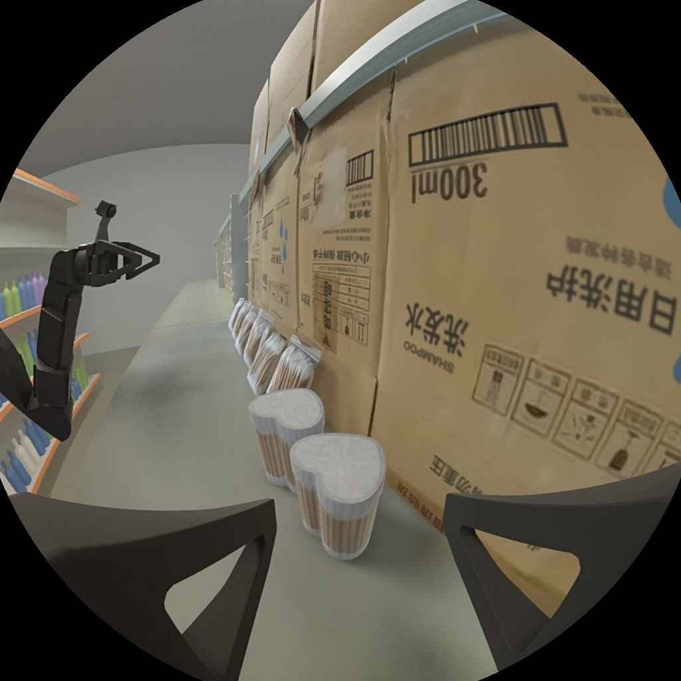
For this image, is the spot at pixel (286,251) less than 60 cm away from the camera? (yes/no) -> yes
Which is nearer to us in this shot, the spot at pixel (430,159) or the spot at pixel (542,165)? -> the spot at pixel (542,165)
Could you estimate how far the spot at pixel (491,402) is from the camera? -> 10.7 cm
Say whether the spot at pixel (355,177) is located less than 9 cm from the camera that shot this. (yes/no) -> no
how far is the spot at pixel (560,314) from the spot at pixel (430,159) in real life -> 10.8 cm
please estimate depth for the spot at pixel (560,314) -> 7.5 cm
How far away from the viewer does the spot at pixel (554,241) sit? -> 7.1 cm
